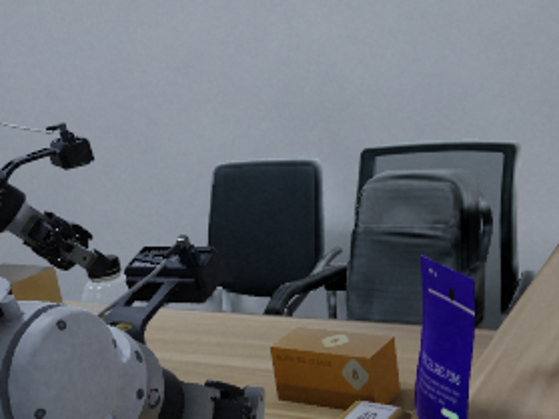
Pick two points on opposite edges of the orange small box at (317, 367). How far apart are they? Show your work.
Physical span ≈ 16.8 cm
Endpoints: (272, 363), (398, 376)
Apparent span = √((398 - 272)² + (376 - 363)²) = 127 px
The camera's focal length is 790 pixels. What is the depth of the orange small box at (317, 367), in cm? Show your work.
Distance = focal length × physical span / apparent span = 790 × 16.8 / 127 = 104.5 cm
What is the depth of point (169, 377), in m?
0.531
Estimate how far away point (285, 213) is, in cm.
240.3
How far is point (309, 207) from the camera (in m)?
2.358
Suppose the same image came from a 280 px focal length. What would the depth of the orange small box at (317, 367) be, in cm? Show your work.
Distance = focal length × physical span / apparent span = 280 × 16.8 / 127 = 37.0 cm
